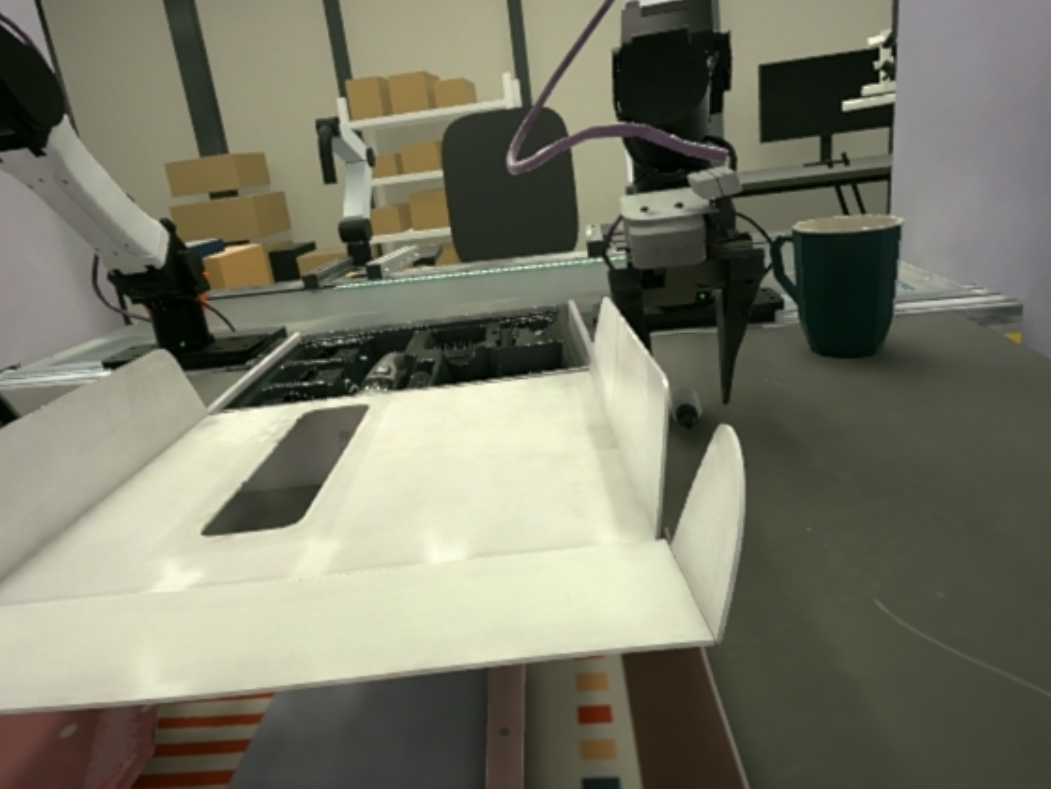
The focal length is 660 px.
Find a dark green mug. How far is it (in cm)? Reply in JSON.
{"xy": [851, 303], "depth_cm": 54.4}
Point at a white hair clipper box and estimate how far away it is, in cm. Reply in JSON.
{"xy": [539, 549], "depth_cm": 24.0}
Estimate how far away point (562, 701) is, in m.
0.252
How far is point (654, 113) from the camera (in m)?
0.405
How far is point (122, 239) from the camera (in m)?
0.696
